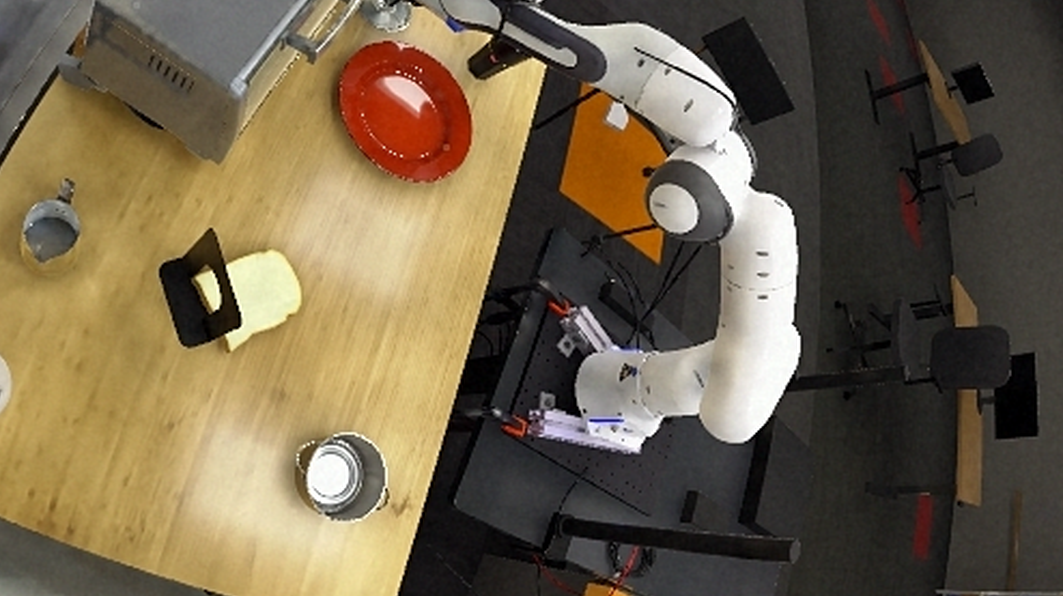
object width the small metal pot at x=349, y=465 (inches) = 5.1
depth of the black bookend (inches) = 31.7
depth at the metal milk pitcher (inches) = 28.4
